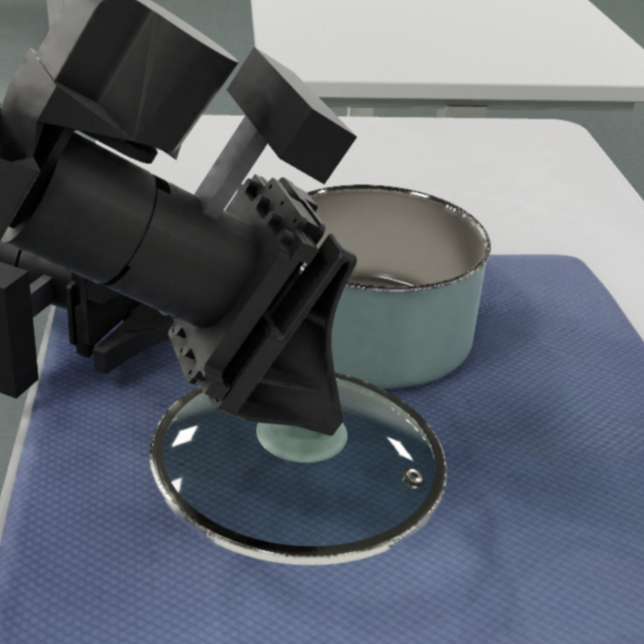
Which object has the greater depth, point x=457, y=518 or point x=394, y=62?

Looks like point x=394, y=62.

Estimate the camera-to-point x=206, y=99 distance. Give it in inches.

That's 17 inches.

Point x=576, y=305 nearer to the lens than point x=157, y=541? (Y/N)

N

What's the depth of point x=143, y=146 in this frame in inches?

That's 17 inches.

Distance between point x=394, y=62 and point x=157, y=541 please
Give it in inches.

Just about 39 inches.

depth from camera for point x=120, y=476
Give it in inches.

Close to 25 inches.

